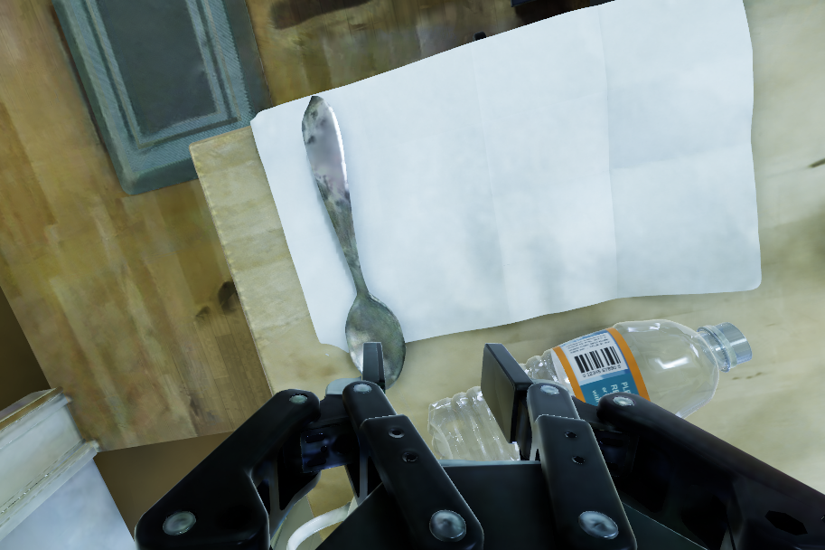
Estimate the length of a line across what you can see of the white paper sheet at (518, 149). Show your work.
Physical size ~ 17.4 cm
Edges: (490, 37), (560, 312)
Size in the image = sqrt((560 - 490)**2 + (312 - 37)**2) = 284 px
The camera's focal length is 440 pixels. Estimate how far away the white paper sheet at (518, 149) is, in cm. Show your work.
Depth = focal length * physical size / size in the image = 440 * 17.4 / 284 = 27.0 cm
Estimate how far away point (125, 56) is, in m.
1.15
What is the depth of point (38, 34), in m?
1.16
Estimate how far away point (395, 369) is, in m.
0.31
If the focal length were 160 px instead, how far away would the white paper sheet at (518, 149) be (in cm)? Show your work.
Depth = focal length * physical size / size in the image = 160 * 17.4 / 284 = 9.8 cm
